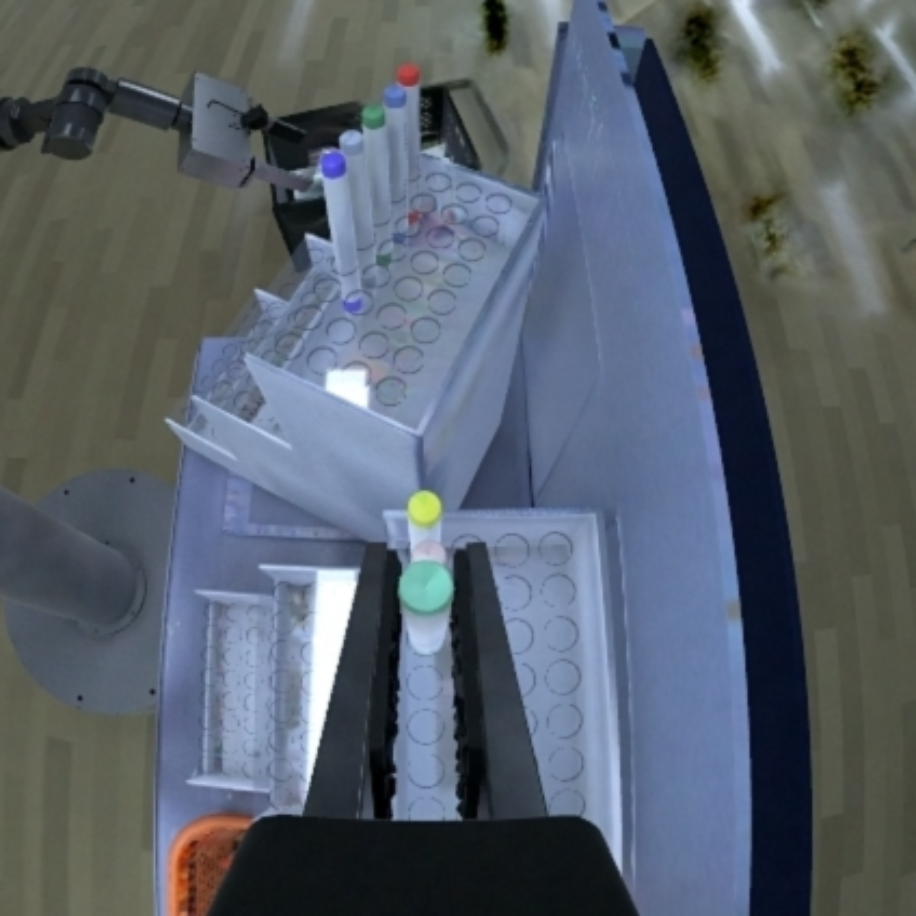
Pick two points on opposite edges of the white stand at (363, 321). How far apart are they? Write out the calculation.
Physical span ≈ 18.6 cm
Endpoints: (274, 277), (506, 392)
Span in the image = √((506 - 274)² + (392 - 277)²) = 259 px
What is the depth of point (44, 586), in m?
0.871
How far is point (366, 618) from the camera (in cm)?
10.8
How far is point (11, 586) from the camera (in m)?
0.805
